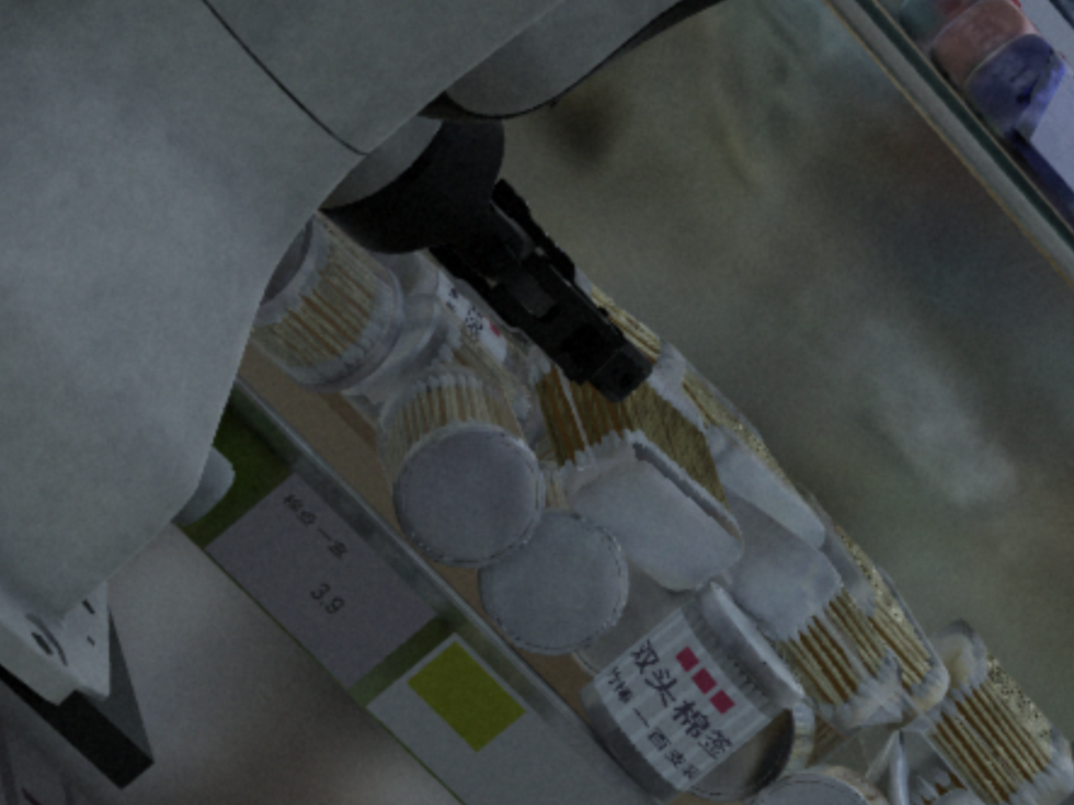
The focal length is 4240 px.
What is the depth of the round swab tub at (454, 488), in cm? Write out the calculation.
Real span ≈ 5.6 cm
Edges: (390, 488), (525, 443)
Span in the image = √((525 − 390)² + (488 − 443)²) = 142 px
Distance = focal length × real span ÷ span in the image = 4240 × 5.6 ÷ 142 = 167.2 cm
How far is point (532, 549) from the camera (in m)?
1.680
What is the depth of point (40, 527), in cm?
108.3
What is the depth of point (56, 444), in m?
1.077
